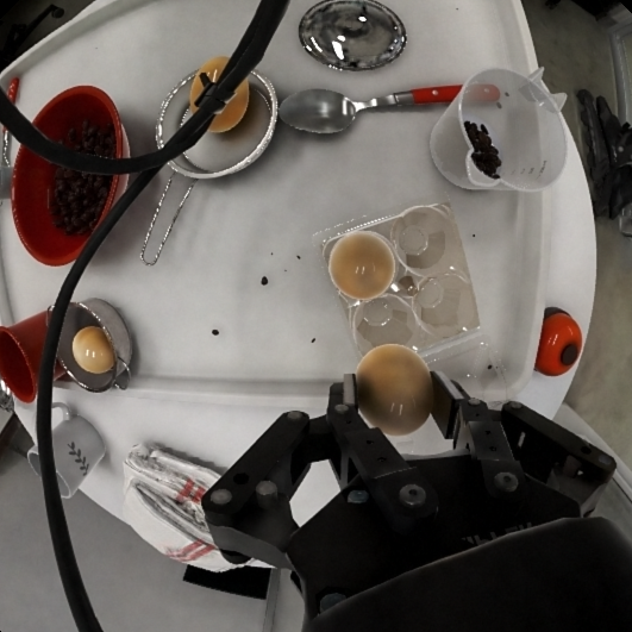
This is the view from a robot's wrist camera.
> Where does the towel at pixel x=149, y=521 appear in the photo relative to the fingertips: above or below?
Below.
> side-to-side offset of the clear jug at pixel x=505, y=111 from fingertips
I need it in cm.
Right by 9.8 cm.
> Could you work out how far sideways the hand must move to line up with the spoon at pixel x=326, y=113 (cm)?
Left by 3.7 cm.
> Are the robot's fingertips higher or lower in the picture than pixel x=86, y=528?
Higher.
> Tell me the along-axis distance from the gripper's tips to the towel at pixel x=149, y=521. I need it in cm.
4.4 cm.
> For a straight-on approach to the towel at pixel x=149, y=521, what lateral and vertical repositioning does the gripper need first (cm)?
Left by 24.3 cm, down by 21.7 cm.
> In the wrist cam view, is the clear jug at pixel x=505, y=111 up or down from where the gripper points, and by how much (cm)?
Up by 19.1 cm.
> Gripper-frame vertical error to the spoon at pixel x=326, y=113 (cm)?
Up by 18.6 cm.
